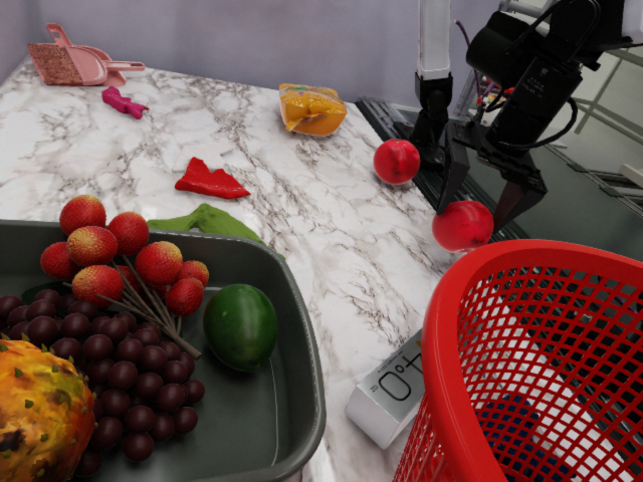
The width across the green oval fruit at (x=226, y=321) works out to 2.6 inches.
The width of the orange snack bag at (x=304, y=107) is 4.9 inches.
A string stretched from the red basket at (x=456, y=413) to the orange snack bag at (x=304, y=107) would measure 29.3 inches.
